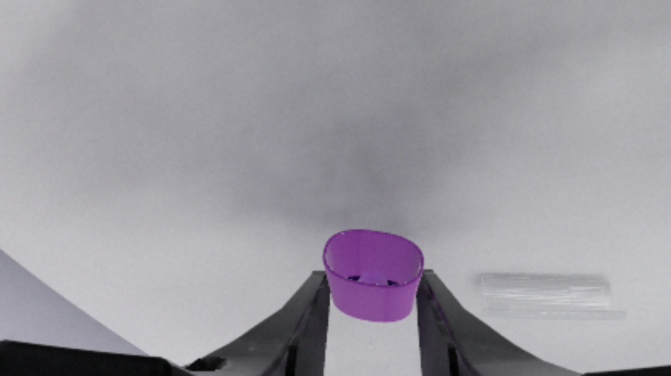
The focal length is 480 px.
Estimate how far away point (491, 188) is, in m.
0.14
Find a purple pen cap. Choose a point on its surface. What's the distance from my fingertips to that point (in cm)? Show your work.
Where the fingertips would meet: pixel (373, 262), depth ≈ 14.4 cm
Purple pen cap: pixel (384, 265), depth ≈ 14.6 cm
Forward = object depth - fingertip depth = 14.6 - 14.4 = 0.2 cm
Right of the fingertips ≈ 0.3 cm
Down from the fingertips ≈ 0.1 cm
Straight-line distance = √(forward² + right² + down²) = √(0.2² + 0.3² + 0.1²) = 0.4 cm
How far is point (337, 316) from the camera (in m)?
0.22
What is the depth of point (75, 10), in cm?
10.3
